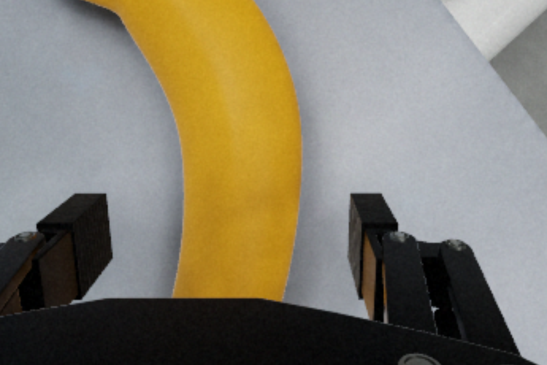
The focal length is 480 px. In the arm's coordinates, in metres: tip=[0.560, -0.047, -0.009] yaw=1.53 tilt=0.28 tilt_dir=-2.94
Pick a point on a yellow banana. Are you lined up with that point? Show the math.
Yellow banana: at (221, 38)
Spot straight below the gripper: (243, 216)
Gap right in the image ≈ -0.006 m
Gap up in the image ≈ 0.054 m
Image right, in the arm's axes = (cos(yaw), sin(yaw)) = (cos(1.53), sin(1.53)) = (0.041, 0.999)
Image up, in the arm's axes = (-sin(yaw), cos(yaw)) = (-0.999, 0.041)
Move = gap right × image right + gap up × image up = -0.006 × (0.041, 0.999) + 0.054 × (-0.999, 0.041) = (-0.054, -0.004) m
Target = tip + move = (0.560, -0.047) + (-0.054, -0.004) = (0.506, -0.051) m
Distance to move = √((-0.054)² + (-0.004)²) = 0.054 m
Lined up (within 0.02 m)? 0.054 ≥ 0.02, so no
